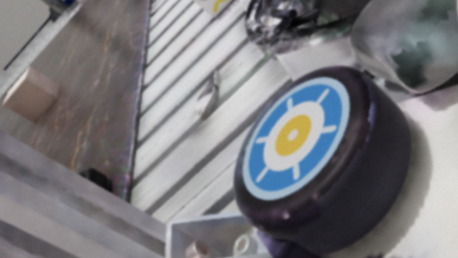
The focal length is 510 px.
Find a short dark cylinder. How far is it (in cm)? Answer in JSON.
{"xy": [356, 173], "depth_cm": 16.7}
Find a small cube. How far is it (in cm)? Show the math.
Pixel: (32, 96)
Edge pixels: (20, 114), (44, 75)
Span in the image = √((44 − 20)² + (114 − 75)²) = 46 px
Physical span ≈ 6.6 cm
Depth = focal length × physical span / span in the image = 510 × 6.6 / 46 = 73.2 cm
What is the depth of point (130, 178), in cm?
36.8
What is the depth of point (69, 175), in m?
0.201
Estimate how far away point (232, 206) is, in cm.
26.1
